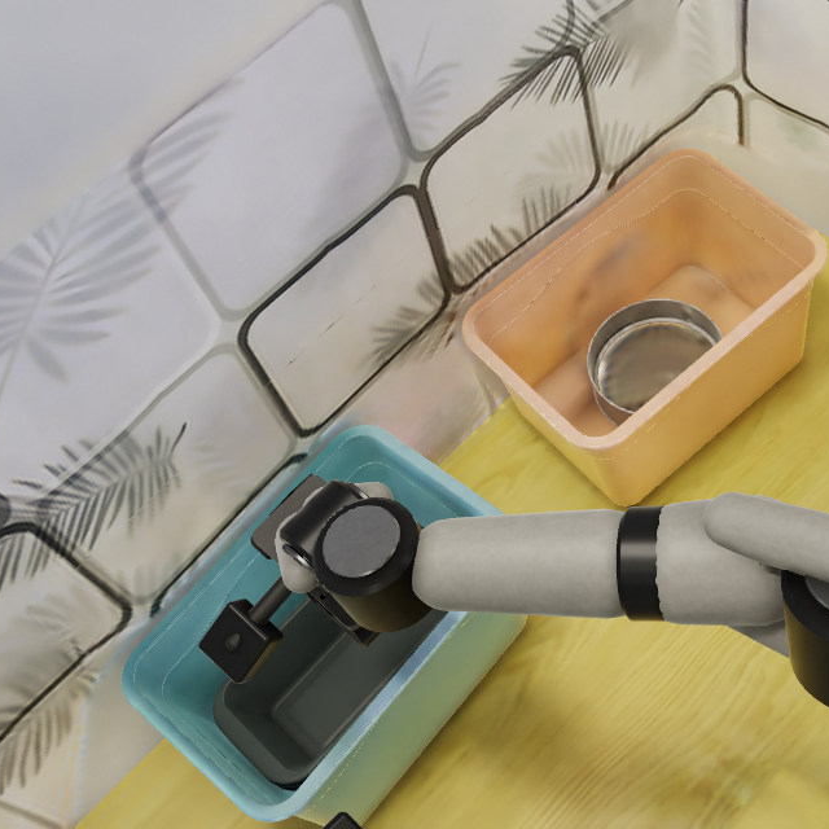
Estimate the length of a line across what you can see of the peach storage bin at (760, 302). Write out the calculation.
True size ≈ 32.6 cm
Edges: (532, 424), (782, 206)
Size in pixels = √((782 − 532)² + (424 − 206)²) = 332 px
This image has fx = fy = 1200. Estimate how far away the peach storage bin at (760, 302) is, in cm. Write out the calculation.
Depth = focal length × true size / size in pixels = 1200 × 32.6 / 332 = 117.8 cm
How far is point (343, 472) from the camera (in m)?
1.13
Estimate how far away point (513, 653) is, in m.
1.16
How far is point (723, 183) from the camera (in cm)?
121.3
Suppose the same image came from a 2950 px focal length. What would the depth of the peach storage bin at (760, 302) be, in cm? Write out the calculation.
Depth = focal length × true size / size in pixels = 2950 × 32.6 / 332 = 289.7 cm
